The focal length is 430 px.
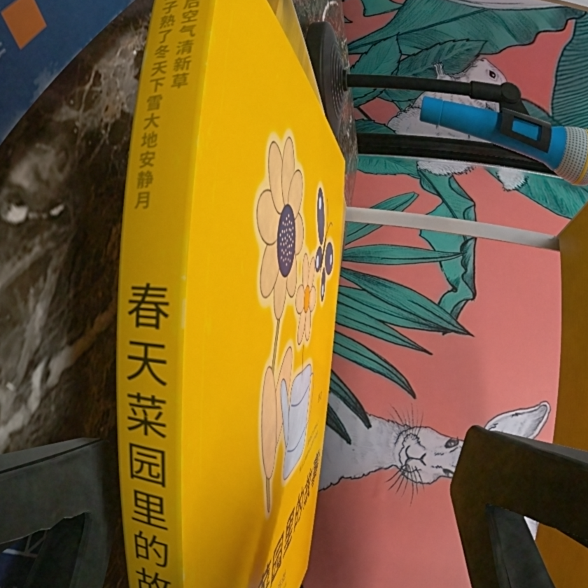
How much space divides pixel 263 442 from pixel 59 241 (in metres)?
0.069

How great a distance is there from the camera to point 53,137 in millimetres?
86

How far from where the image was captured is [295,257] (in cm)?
11.4

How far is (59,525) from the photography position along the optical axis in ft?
0.191

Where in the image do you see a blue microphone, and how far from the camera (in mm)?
(577, 150), 291 mm

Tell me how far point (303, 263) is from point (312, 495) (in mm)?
117

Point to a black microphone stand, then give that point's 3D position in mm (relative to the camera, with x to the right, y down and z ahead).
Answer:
(322, 61), at (24, -186, 309)

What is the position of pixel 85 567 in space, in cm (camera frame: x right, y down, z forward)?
(-3.4, 4.3, 5.3)

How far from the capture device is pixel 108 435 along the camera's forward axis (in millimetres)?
113

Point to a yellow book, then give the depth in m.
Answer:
(243, 423), 0.083 m

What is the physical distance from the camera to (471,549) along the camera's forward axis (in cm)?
6.4

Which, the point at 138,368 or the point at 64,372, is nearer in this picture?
the point at 138,368

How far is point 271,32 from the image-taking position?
82 millimetres

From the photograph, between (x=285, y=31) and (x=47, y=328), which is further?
(x=285, y=31)

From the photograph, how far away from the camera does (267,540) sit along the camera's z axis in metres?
0.108

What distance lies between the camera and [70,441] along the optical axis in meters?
0.065

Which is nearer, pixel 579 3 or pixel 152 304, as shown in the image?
pixel 152 304

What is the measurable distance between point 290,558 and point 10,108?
0.168 metres

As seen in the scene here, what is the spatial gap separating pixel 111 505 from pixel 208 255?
0.165ft

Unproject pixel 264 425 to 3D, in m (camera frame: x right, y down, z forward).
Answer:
(-0.007, 0.031, 0.097)
